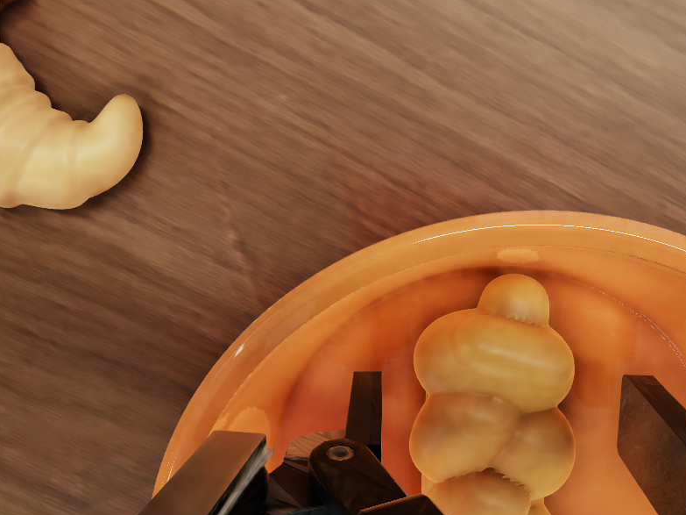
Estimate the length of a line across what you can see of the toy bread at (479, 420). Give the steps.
Real size ≈ 3.6 cm
Edge pixels: (415, 420), (567, 420)
Size in the image = 567 − 415 = 152 px
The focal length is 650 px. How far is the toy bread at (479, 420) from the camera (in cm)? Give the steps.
Depth = focal length × real size ÷ size in the image = 650 × 3.6 ÷ 152 = 15.4 cm
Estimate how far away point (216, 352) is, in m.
0.17
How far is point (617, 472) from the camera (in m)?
0.18
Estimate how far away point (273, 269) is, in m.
0.17
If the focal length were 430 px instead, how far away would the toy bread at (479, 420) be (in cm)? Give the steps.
Depth = focal length × real size ÷ size in the image = 430 × 3.6 ÷ 152 = 10.2 cm
